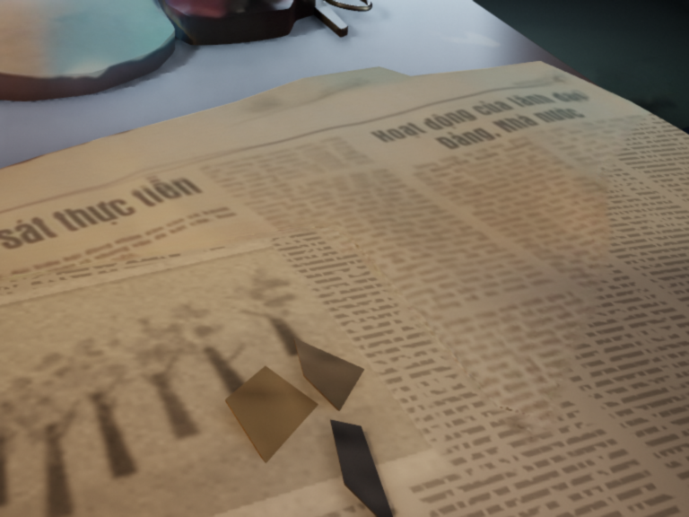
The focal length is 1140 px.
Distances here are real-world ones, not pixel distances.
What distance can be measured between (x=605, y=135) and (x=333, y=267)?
160 mm

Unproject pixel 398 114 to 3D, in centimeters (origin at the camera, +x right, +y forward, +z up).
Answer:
(2.0, 42.7, 5.4)

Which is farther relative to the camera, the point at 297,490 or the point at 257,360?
the point at 257,360

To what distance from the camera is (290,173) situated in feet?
1.221

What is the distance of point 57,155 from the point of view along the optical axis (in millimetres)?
388

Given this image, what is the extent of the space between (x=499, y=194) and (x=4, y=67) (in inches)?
8.35

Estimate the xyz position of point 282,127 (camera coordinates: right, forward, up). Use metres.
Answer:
(-0.022, 0.413, 0.047)

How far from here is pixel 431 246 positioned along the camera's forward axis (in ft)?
1.063

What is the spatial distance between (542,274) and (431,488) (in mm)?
100

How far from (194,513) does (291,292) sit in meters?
0.086

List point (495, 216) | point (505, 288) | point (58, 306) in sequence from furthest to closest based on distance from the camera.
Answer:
point (495, 216)
point (505, 288)
point (58, 306)

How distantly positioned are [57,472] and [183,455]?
0.025m

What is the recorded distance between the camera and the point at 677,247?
13.44 inches

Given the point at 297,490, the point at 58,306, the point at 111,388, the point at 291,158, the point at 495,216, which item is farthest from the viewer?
the point at 291,158

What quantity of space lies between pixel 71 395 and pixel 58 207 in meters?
0.110

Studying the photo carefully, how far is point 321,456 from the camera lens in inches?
9.31

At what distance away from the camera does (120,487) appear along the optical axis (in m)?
0.223

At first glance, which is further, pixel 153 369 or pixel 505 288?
pixel 505 288

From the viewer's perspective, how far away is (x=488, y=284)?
0.306m

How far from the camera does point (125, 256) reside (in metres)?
0.308

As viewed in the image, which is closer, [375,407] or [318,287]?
[375,407]

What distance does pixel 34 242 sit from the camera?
31.5 cm

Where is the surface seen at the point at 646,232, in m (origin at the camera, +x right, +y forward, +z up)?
(0.092, 0.349, 0.008)
